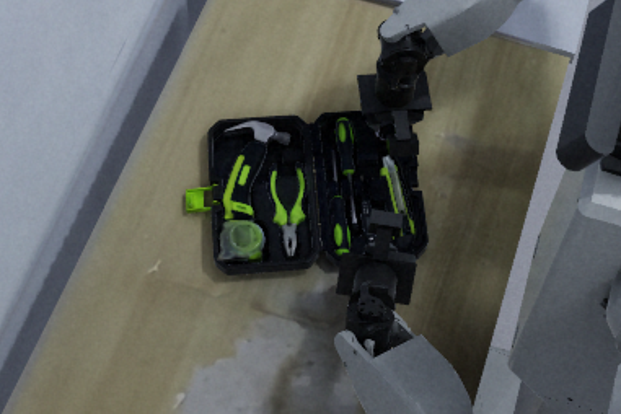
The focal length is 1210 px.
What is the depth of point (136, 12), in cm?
185.6
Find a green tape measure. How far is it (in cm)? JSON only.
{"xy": [246, 233], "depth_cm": 174.2}
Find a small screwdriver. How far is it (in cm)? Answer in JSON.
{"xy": [341, 229], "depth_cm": 176.1}
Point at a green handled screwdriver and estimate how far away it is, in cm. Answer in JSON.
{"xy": [347, 170], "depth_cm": 181.7}
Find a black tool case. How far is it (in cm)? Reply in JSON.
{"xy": [370, 162], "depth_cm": 183.6}
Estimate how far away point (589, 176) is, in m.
1.10
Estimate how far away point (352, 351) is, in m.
1.49
